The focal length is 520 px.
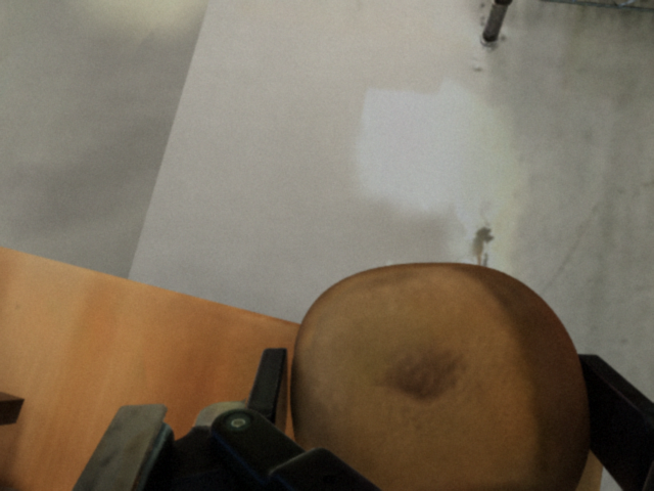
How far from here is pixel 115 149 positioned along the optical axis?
0.858 metres

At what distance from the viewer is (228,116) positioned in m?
0.849

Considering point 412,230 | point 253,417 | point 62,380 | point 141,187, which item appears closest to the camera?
point 253,417

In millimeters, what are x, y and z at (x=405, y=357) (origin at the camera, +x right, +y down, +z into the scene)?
(20, 28, 130)

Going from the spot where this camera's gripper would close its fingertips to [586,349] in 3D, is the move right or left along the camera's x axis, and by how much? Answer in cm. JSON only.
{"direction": "right", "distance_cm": 32.6}

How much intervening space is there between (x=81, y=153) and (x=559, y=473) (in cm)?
89.8

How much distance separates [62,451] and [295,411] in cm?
9.9

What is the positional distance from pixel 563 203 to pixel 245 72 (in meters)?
0.543

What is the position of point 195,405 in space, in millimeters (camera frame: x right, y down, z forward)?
(-47, 57, 183)

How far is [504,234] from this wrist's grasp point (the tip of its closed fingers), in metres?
0.635

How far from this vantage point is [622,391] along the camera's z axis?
13.0 cm

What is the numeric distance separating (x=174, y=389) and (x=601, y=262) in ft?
2.321

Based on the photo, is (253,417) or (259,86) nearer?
(253,417)

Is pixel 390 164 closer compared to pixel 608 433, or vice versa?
pixel 608 433

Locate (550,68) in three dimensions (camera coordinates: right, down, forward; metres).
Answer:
(0.348, -0.276, 0.806)

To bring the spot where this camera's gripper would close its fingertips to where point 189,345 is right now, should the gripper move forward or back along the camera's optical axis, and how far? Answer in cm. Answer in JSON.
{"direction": "forward", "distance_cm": 2.0}

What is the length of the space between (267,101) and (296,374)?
29.83 inches

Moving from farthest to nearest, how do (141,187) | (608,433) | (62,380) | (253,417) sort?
(141,187)
(62,380)
(608,433)
(253,417)

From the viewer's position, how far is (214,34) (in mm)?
885

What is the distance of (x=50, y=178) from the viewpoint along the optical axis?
2.821 ft

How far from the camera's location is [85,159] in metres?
0.861

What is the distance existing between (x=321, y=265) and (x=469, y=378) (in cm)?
65.3

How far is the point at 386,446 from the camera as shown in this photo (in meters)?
0.127

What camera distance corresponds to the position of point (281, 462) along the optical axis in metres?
0.096

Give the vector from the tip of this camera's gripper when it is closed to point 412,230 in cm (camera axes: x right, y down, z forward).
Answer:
(9.7, -5.8, 60.6)

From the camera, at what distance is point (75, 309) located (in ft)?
0.642

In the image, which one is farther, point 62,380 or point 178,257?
point 178,257
